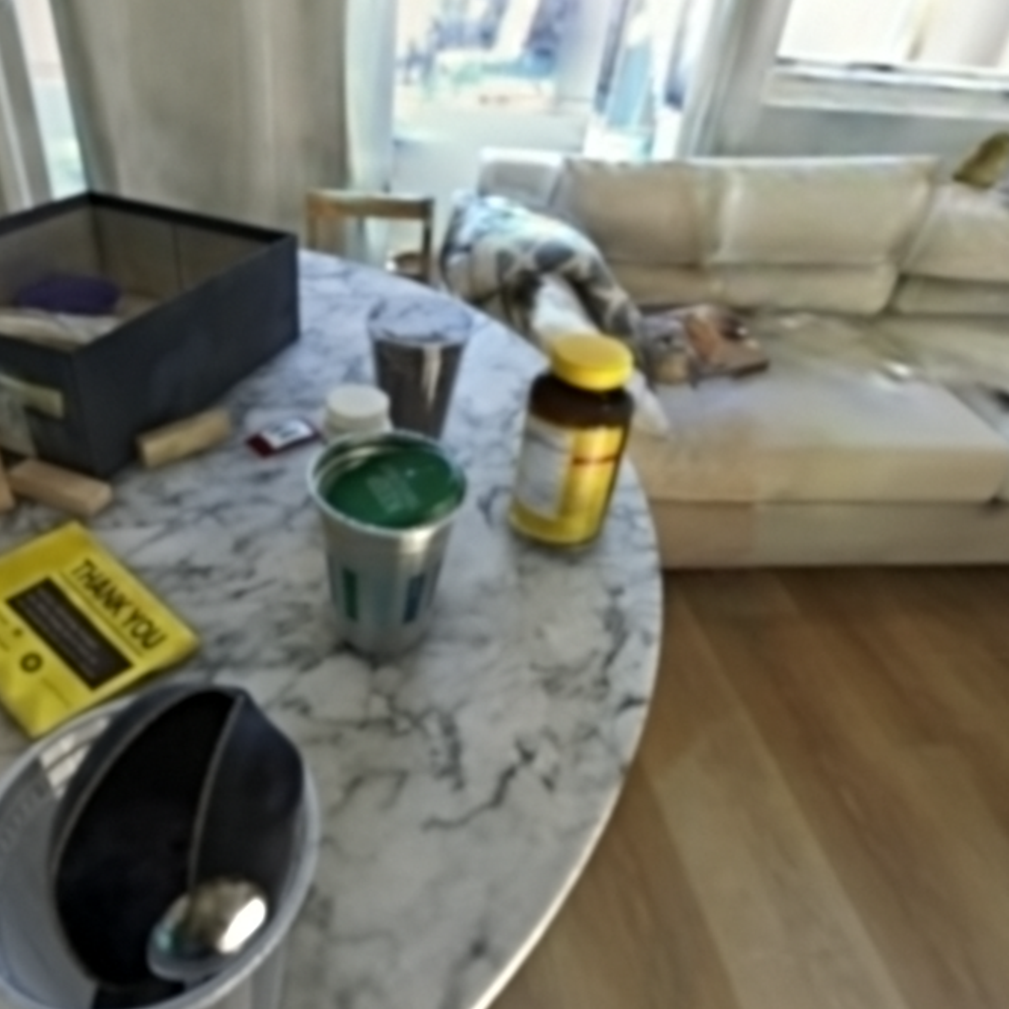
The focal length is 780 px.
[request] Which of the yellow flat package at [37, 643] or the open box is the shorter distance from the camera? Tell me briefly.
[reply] Going with the yellow flat package.
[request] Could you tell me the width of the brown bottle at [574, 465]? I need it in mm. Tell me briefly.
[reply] 73 millimetres wide.
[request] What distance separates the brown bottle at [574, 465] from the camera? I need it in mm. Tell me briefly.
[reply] Around 544 millimetres.
